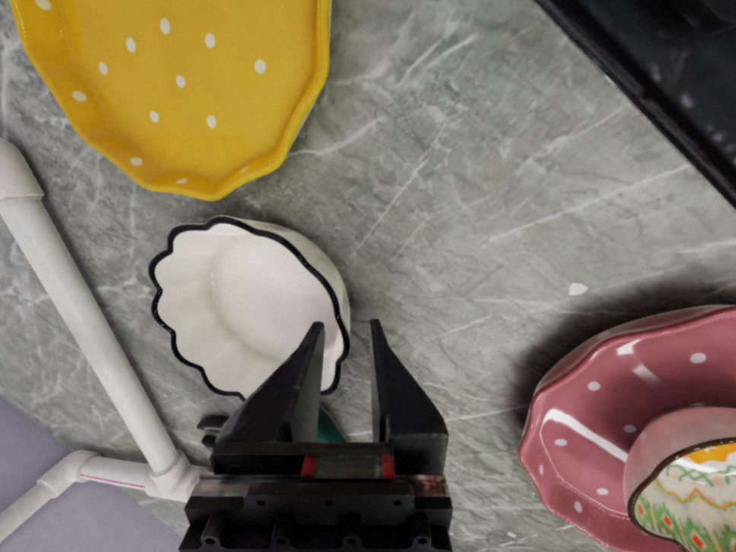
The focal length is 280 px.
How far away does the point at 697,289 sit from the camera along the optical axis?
0.508 ft

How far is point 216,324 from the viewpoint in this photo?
0.760ft

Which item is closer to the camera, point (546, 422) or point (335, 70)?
point (335, 70)

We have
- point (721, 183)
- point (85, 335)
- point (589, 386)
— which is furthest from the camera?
point (85, 335)

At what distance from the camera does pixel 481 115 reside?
0.15 metres

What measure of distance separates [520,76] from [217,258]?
220 mm

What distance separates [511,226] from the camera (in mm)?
164

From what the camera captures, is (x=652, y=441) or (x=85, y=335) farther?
(x=85, y=335)

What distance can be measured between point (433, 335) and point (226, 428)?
141 mm

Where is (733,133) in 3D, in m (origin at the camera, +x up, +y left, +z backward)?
(0.064, -0.163, -0.127)

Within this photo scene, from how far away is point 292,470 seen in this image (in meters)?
0.10

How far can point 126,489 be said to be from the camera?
42.9cm

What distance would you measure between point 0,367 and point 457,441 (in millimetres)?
587

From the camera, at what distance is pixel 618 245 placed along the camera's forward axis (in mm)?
155

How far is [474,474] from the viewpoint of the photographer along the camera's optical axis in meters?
0.25

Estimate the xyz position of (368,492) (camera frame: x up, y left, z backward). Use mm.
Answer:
(-62, 0, -84)

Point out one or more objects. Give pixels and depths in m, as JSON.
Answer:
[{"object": "white pvc pipe stand", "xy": [20, 189], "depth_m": 0.219}]

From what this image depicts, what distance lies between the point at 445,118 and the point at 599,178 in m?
0.08
